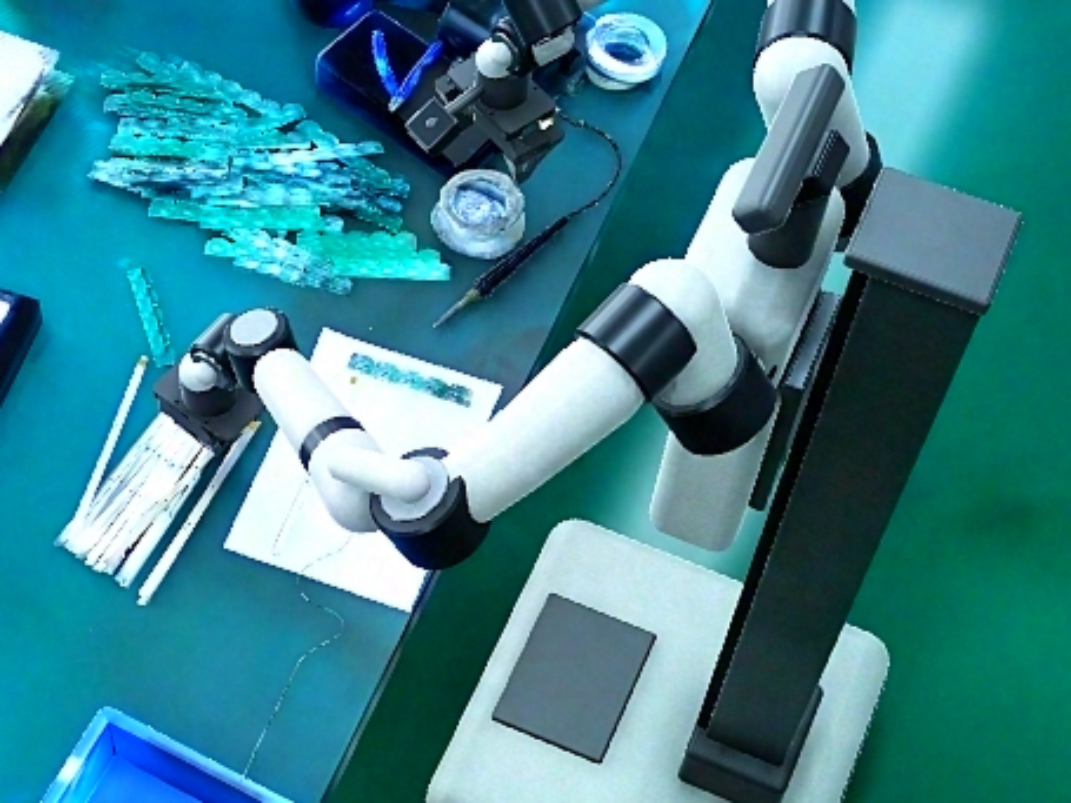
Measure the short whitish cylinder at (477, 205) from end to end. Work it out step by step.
Real span ≈ 10.1 cm
Endpoints: (477, 169), (477, 258)
Span in pixels = 258 - 169 = 89 px
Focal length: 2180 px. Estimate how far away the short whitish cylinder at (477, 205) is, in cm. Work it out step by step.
Distance = focal length * real span / span in pixels = 2180 * 10.1 / 89 = 247.4 cm
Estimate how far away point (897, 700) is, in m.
2.98
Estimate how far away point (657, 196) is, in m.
3.42
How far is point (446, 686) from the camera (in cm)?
297.3
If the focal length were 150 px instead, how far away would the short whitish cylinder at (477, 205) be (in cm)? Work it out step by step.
Distance = focal length * real span / span in pixels = 150 * 10.1 / 89 = 17.0 cm
